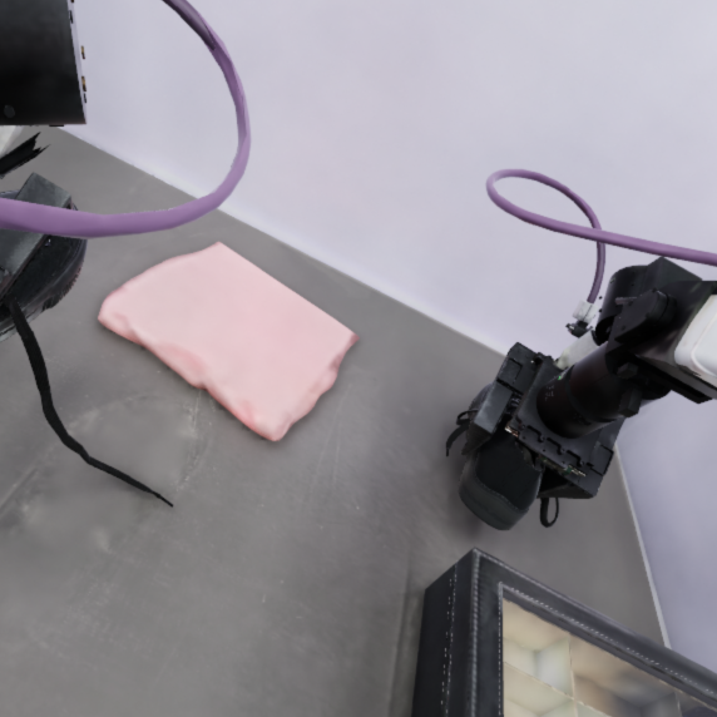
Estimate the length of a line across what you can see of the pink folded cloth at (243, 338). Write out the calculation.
Actual size ≈ 24.8 cm
Edge pixels: (145, 270), (322, 394)
Apparent size = √((322 − 145)² + (394 − 270)²) = 216 px
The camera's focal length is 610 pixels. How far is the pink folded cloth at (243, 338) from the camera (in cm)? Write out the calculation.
Distance = focal length × actual size / apparent size = 610 × 24.8 / 216 = 70.0 cm
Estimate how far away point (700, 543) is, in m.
0.711
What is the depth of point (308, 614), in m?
0.497
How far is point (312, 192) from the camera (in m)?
0.885
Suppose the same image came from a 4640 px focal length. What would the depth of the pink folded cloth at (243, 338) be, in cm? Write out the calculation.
Distance = focal length × actual size / apparent size = 4640 × 24.8 / 216 = 532.7 cm
